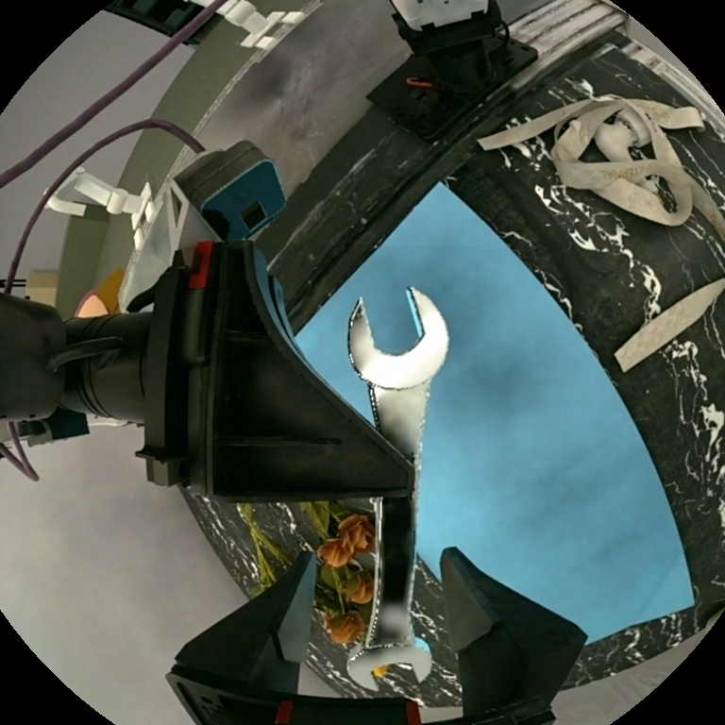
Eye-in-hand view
Q1. Checking: how far is the cream ribbon at (636,197) from my camera right now? A rough figure will do.
A1. 15 cm

Q2. How much distance separates the camera from the silver wrench at (396,378)? A rough figure will do.
A2. 12 cm

Q3. closer to camera: pixel (296,532) or pixel (552,546)?
A3. Pixel (552,546)

Q4. Estimate the extra distance from the camera to pixel (338,371) compared with pixel (523,274). A rough figure will do.
A4. 10 cm

Q5. If I'm looking through this camera, how far away is pixel (257,496)? A rough figure will do.
A5. 10 cm

Q6. How far does pixel (460,307) lie from the point of view of this shot? A rough figure will do.
A6. 26 cm

Q7. Find the distance between pixel (599,588) and the camera. A rough figure will do.
A7. 19 cm

